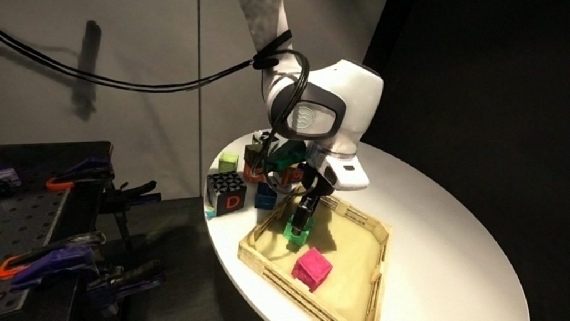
- deeper object, the pink cube @ x=318, y=270 vs the spot at pixel x=387, y=56: The spot at pixel x=387, y=56
- deeper object, the spot at pixel x=196, y=180 vs the spot at pixel x=151, y=28: The spot at pixel x=196, y=180
- deeper object, the spot at pixel x=378, y=126 vs the spot at pixel x=488, y=238: The spot at pixel x=378, y=126
- deeper object, the spot at pixel x=395, y=65 vs the spot at pixel x=487, y=150: The spot at pixel x=395, y=65
- distance the spot at pixel x=387, y=56 to the pink cube @ x=318, y=270: 145.6 cm
